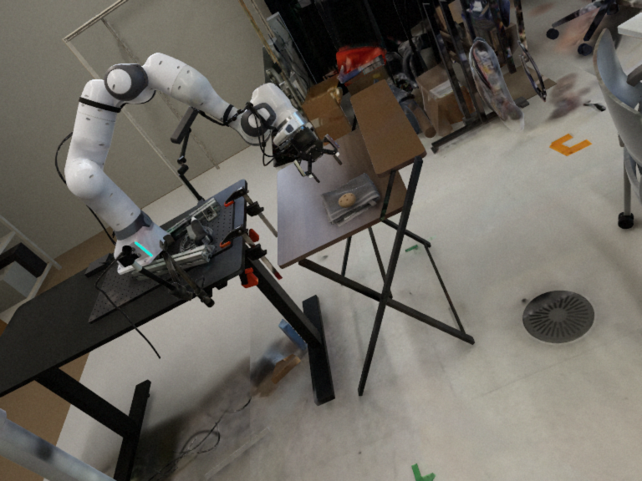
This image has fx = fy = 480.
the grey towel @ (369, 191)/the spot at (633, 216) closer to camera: The grey towel @ (369, 191).
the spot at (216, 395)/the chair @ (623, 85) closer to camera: The chair @ (623, 85).
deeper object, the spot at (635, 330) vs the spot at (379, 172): The spot at (635, 330).
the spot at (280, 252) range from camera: 1.51 meters.
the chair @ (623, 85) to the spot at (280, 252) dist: 1.14 meters.
